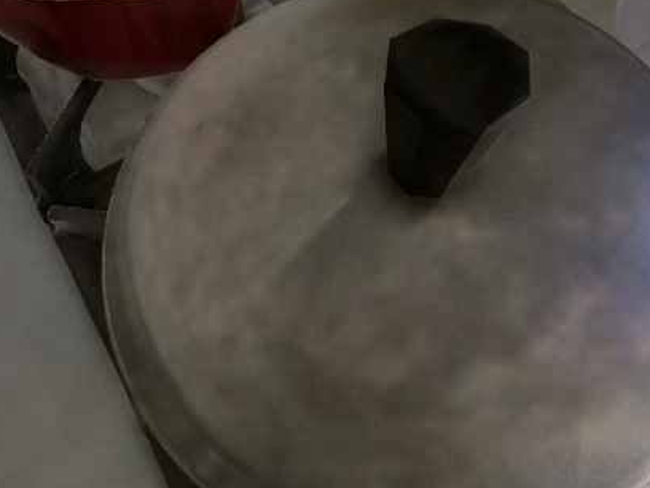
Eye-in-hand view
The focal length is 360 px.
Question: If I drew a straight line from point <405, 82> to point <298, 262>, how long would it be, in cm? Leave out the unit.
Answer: 3.8

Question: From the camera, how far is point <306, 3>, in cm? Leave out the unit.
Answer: 11.1

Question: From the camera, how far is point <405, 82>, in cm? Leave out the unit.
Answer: 5.3

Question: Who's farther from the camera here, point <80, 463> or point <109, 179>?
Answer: point <109, 179>

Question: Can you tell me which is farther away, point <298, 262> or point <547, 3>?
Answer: point <547, 3>

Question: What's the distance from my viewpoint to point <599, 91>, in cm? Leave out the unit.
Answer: 8.3

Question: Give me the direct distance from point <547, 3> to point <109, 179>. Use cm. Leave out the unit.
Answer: 20.6

